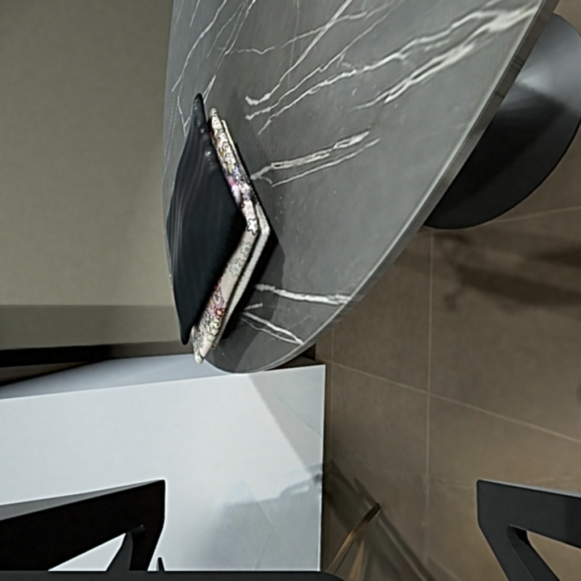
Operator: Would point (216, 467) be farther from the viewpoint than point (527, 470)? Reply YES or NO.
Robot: YES
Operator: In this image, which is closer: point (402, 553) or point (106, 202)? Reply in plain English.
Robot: In this photo, of point (402, 553) and point (106, 202), the one closer to the camera is point (402, 553).
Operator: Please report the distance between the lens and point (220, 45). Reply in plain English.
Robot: From where the picture was taken, point (220, 45) is about 62.9 centimetres away.
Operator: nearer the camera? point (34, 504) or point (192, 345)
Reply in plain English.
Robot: Comparing how far point (34, 504) and point (192, 345) are from the camera, the nearer is point (34, 504).
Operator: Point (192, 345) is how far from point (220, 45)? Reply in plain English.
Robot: The 3D distance between point (220, 45) and point (192, 345) comes to 142.4 centimetres.
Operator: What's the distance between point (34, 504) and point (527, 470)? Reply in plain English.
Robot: The distance separating point (34, 504) and point (527, 470) is roughly 110.5 centimetres.
